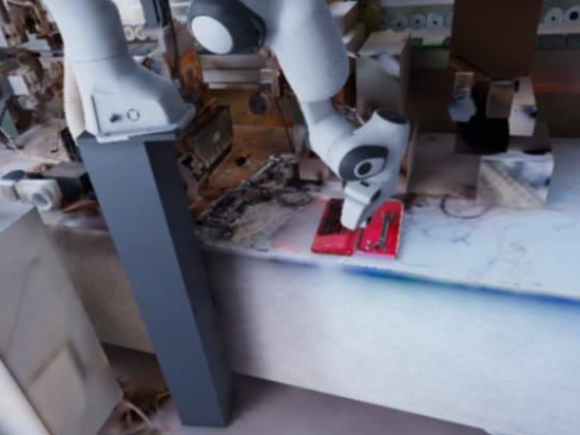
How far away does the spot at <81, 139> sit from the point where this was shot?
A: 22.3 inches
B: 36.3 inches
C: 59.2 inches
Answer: B
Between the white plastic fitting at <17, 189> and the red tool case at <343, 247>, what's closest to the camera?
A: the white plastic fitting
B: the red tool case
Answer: B
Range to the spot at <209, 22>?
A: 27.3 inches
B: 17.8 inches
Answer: A
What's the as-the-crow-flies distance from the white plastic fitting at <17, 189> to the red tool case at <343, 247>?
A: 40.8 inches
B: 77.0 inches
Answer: A
